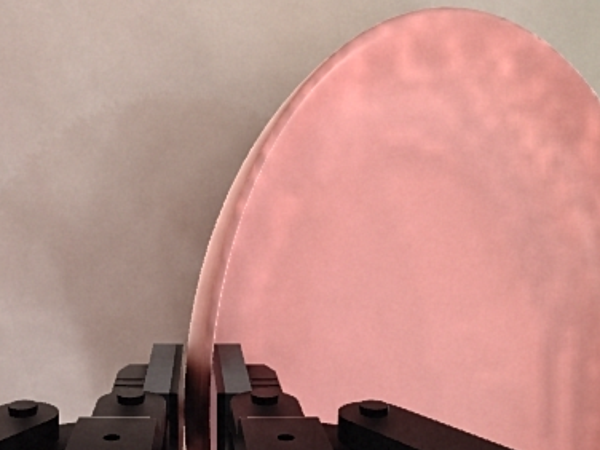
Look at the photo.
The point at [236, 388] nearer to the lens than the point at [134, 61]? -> Yes.
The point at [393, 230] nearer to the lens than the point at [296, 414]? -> No.
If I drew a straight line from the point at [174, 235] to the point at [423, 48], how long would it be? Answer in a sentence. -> As the crow flies, the point at [174, 235] to the point at [423, 48] is 8.5 centimeters.
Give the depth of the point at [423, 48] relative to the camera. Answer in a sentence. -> Measured from the camera, the point at [423, 48] is 26.2 centimeters away.
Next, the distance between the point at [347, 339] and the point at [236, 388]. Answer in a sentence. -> In the real scene, the point at [347, 339] and the point at [236, 388] are separated by 8.3 centimeters, point to point.
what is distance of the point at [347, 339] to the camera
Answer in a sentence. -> The distance from the camera to the point at [347, 339] is 25.5 centimeters.
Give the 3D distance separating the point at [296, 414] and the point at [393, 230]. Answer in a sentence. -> A string stretched from the point at [296, 414] to the point at [393, 230] would measure 11.7 centimeters.
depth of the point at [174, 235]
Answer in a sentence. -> The point at [174, 235] appears at a camera distance of 26.9 centimeters.
